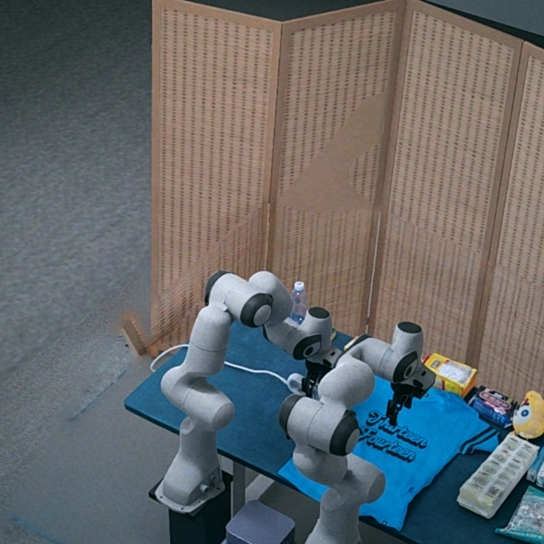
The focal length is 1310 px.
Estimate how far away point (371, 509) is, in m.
3.950
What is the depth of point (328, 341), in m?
4.105
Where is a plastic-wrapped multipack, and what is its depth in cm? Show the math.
Location: (515, 455)
Edge pixels: (482, 463), (514, 487)
Size in pixels = sqrt((514 - 482)^2 + (487 - 463)^2) = 40 px
Physical size: about 11.9 cm
Depth = focal length * physical size / size in pixels = 1310 * 11.9 / 40 = 389.7 cm
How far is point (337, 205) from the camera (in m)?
5.119
